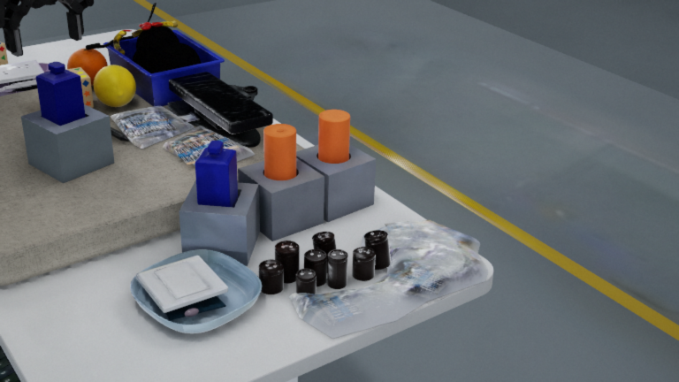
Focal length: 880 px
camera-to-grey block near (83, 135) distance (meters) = 1.24
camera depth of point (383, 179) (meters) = 2.89
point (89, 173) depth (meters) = 1.27
